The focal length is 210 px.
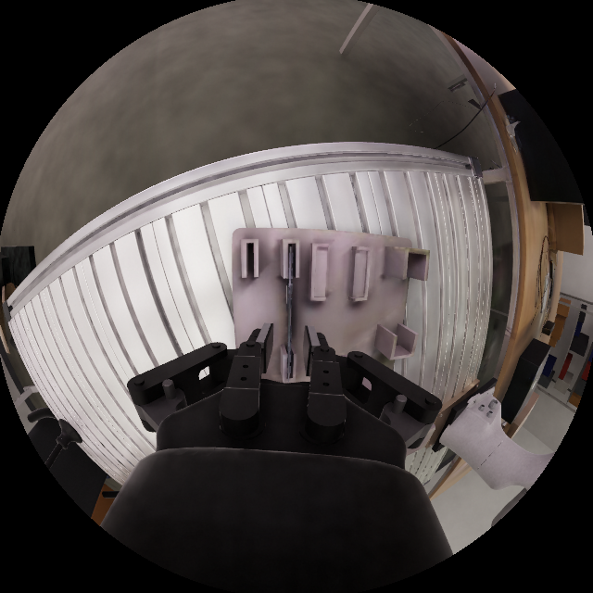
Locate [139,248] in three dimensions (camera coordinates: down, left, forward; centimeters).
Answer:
(-5.1, 16.8, 17.5)

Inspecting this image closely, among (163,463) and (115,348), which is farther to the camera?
(115,348)

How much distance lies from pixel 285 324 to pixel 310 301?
0.036 m

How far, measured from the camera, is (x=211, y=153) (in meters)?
0.761

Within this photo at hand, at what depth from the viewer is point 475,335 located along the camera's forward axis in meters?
0.311

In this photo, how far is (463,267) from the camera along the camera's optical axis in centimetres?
26.0

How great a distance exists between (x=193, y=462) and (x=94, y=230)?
278 mm

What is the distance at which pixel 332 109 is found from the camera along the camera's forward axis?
79.5 centimetres

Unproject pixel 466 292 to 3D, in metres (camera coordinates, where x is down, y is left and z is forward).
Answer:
(-0.007, -0.291, 0.274)

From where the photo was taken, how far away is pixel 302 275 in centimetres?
20.9

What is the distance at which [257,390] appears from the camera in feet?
0.208

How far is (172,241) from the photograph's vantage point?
0.190 metres

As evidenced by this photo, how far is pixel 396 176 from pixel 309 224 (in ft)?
0.432

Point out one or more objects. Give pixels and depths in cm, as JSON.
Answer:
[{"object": "dark memory module", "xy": [289, 292], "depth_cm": 17.9}]

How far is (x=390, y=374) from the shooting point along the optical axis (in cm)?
8.8

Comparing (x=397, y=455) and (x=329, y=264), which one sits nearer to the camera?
(x=397, y=455)

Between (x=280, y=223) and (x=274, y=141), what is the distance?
35.71 inches

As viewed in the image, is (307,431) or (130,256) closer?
(307,431)
